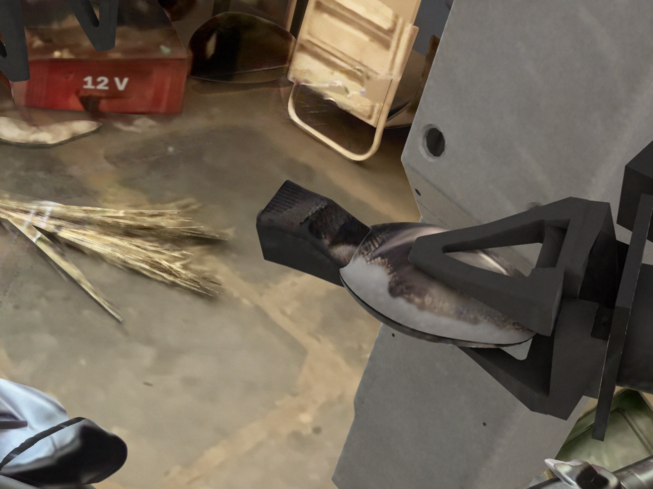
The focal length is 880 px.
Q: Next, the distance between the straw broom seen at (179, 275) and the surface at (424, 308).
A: 202.7 centimeters
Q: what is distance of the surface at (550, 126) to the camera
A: 64.7 centimeters
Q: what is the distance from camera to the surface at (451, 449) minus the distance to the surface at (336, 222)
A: 44.3 centimeters
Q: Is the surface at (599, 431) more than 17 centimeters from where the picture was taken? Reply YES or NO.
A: YES
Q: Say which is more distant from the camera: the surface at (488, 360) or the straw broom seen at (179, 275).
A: the straw broom seen at (179, 275)
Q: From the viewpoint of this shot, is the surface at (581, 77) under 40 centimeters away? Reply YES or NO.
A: NO
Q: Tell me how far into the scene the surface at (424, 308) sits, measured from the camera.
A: 40.7 centimeters
